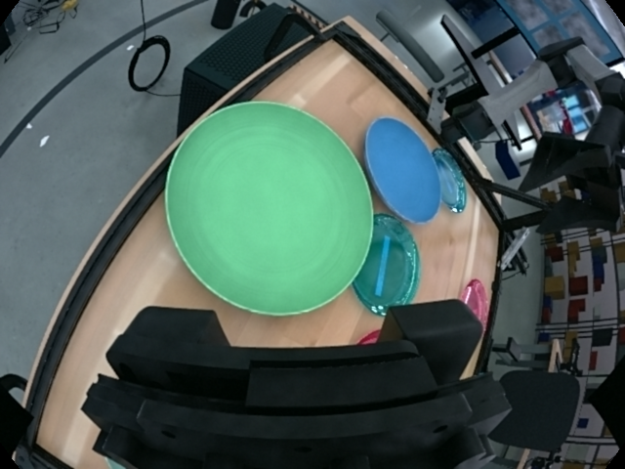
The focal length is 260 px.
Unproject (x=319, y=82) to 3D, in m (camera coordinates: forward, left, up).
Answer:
(0.398, -0.013, 0.265)

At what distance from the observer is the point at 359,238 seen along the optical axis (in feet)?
1.11

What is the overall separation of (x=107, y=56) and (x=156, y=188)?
149.6 centimetres

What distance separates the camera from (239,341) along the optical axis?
26.4 cm

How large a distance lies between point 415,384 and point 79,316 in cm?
29.4

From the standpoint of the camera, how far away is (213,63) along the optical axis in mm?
587

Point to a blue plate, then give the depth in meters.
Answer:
(403,177), 0.449 meters

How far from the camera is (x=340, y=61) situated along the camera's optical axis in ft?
1.45

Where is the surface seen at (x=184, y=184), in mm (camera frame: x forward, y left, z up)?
(246, 135, 53)

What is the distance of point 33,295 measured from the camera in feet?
1.96

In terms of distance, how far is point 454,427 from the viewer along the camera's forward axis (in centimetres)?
2.8

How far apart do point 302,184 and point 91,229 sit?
1.01 m

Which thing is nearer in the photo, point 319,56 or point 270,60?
point 319,56

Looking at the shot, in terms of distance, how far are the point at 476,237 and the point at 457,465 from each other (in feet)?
2.22

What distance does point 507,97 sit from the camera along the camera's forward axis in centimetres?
38.0

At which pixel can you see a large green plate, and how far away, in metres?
(230, 184), 0.289 metres

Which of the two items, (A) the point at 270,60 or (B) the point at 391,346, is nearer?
(B) the point at 391,346

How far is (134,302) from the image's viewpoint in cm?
21.6

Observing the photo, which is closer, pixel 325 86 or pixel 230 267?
pixel 230 267
